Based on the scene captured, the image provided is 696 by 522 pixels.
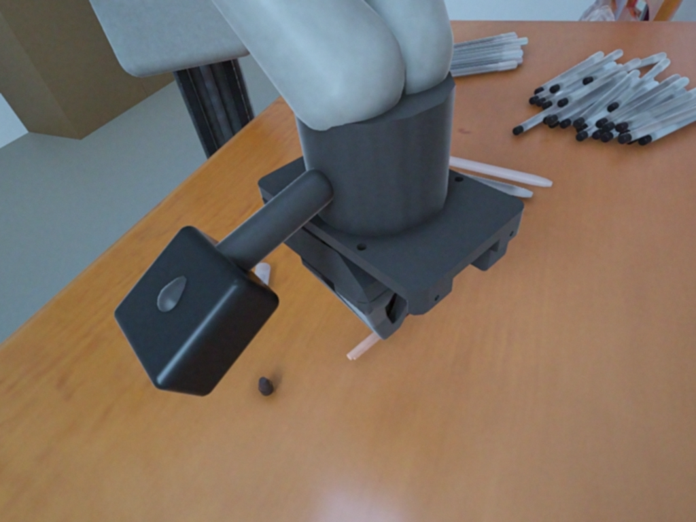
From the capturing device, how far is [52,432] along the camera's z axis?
0.26m

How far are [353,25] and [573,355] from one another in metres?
0.24

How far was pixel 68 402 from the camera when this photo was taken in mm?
269

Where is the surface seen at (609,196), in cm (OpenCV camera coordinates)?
(23.0, -5.7, 35.6)

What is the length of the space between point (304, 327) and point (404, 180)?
0.585ft

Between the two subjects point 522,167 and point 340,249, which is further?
point 522,167

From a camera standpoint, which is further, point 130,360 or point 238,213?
point 238,213

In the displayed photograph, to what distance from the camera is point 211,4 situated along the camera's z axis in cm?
46.5

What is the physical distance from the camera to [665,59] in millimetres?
489

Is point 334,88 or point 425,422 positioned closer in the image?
point 334,88

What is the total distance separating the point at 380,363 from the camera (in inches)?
10.41

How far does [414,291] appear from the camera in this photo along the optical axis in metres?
0.13

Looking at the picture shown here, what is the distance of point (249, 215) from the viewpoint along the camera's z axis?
390 mm

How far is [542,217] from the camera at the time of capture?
1.135ft

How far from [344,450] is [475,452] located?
0.235 feet

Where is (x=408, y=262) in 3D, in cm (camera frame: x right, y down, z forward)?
(2.1, 0.1, 14.2)

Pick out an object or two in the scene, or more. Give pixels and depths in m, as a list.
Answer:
- pale pen barrel (542, 182): 0.368 m

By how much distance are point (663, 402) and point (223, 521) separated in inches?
9.84
